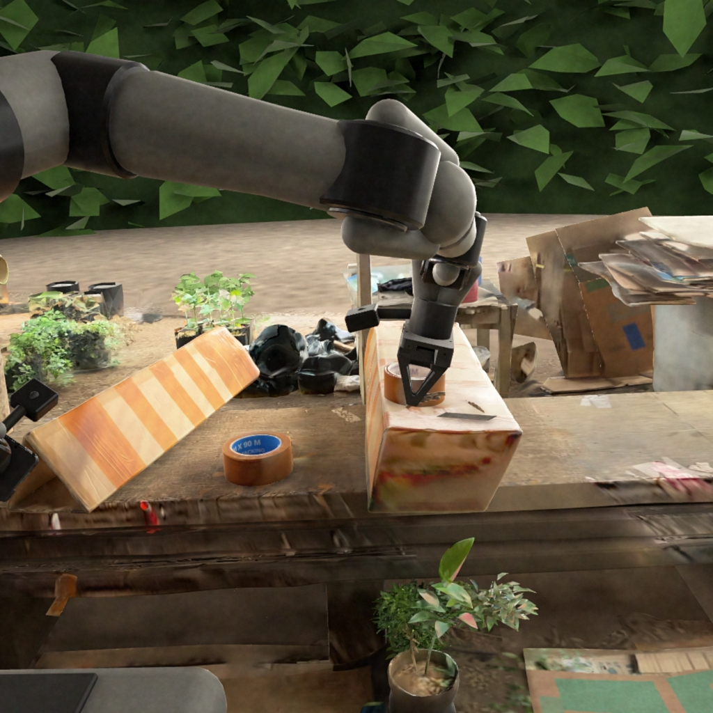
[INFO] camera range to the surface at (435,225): 0.60 m
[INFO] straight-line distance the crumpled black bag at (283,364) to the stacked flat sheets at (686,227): 1.25 m
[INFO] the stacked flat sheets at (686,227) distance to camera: 2.06 m
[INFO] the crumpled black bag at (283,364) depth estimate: 2.35 m
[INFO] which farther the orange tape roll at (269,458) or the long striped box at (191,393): the long striped box
